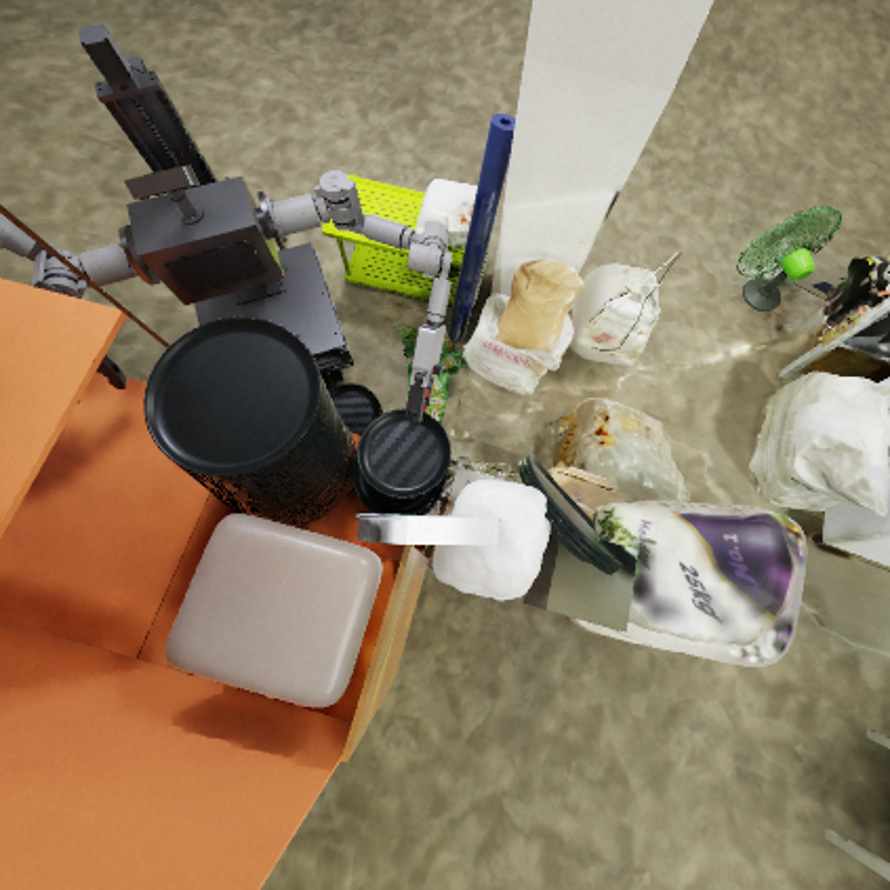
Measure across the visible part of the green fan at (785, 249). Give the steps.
Physical span: about 30.0 cm
Edge pixels: (765, 229), (809, 273)
Apparent span = sqrt((809 - 765)^2 + (273 - 229)^2) = 62 px
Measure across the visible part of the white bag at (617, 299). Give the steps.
Physical span: about 44.0 cm
Edge pixels: (607, 361), (623, 265)
Apparent span = sqrt((623 - 607)^2 + (361 - 265)^2) = 97 px
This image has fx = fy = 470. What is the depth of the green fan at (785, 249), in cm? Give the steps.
Distance = focal length * physical span / apparent span = 470 * 30.0 / 62 = 227.4 cm
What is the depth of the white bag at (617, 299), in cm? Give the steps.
Distance = focal length * physical span / apparent span = 470 * 44.0 / 97 = 213.2 cm
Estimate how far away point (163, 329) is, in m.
2.282
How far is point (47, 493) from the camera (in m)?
1.378
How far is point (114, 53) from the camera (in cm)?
104.5
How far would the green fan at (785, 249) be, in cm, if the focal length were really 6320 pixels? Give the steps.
Distance = focal length * physical span / apparent span = 6320 * 30.0 / 62 = 3058.1 cm
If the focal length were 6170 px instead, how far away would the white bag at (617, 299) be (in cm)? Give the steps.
Distance = focal length * physical span / apparent span = 6170 * 44.0 / 97 = 2798.8 cm
